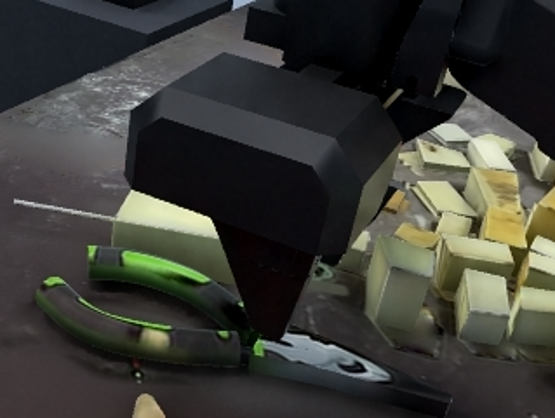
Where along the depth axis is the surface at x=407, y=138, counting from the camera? 33.4cm
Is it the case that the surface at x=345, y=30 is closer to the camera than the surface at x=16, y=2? yes
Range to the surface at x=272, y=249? 28.5cm
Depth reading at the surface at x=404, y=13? 26.0cm
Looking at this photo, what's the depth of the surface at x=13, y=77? 73.8cm
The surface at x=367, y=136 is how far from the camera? 22.4cm
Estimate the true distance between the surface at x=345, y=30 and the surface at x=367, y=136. 5.0cm
